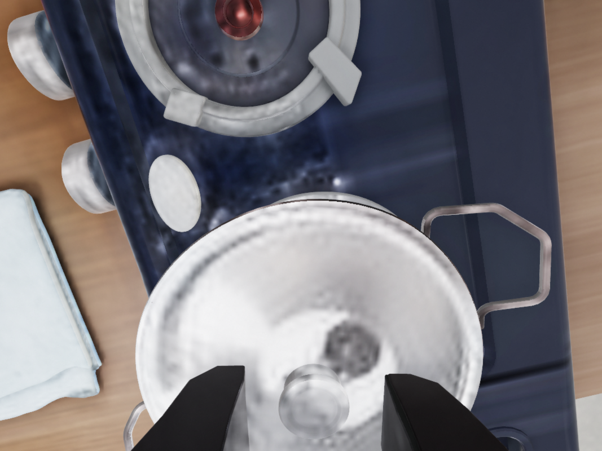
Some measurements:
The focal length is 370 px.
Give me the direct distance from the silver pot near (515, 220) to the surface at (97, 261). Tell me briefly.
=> Estimated: 0.179 m.
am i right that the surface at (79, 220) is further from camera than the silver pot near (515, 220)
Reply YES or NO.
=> YES
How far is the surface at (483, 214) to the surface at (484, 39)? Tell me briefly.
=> It's about 0.058 m.
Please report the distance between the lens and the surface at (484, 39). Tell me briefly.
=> Roughly 0.121 m from the viewpoint.
